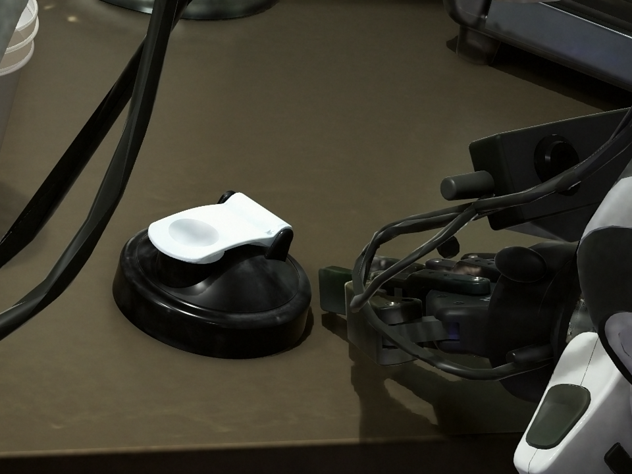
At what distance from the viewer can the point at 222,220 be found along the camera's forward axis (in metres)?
1.188

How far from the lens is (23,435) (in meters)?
1.083

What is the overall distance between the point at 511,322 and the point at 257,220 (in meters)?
0.164

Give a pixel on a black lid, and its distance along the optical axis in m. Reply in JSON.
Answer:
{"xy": [200, 255], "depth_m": 1.156}

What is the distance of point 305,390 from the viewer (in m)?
1.166

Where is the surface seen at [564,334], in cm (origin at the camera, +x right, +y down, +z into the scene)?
(10.7, 4.2, 107.0)

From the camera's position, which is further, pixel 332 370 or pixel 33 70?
pixel 33 70

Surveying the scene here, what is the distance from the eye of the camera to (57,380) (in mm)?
1126

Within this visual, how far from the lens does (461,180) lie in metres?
1.023

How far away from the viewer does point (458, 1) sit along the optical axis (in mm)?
1503

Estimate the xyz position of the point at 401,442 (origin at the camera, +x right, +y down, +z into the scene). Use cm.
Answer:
(4.0, 9.5, 114.9)

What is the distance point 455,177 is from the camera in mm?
1023

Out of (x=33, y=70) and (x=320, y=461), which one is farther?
(x=33, y=70)

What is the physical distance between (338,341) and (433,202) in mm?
171

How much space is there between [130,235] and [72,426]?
0.177 meters

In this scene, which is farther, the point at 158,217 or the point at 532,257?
the point at 158,217

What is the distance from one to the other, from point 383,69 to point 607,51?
0.134 meters

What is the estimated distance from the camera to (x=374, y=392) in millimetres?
1177
